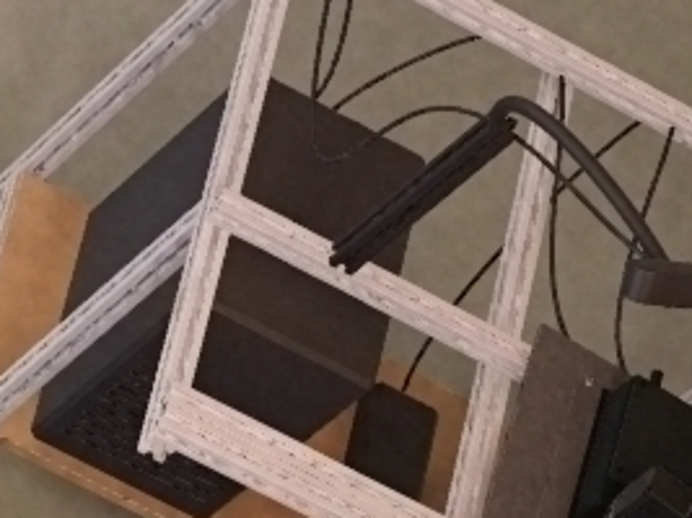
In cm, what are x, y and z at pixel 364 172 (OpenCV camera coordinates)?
(1.4, -6.5, 473.2)

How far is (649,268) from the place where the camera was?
162.49 inches

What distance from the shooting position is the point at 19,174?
4.91m

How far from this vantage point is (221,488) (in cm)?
479.2

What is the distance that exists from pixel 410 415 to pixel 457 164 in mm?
641

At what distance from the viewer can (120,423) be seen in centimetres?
474.8

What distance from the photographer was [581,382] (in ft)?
14.83

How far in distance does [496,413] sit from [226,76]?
2.763 feet

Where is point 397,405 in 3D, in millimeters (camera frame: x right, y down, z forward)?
(41, 115, 4947)

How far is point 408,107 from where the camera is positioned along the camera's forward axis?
537.3 centimetres

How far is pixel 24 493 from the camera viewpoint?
498.5 centimetres

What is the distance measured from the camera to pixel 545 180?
4.63 metres

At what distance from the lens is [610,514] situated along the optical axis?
4.39 metres

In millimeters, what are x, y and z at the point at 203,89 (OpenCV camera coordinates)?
(-119, -142, 5263)
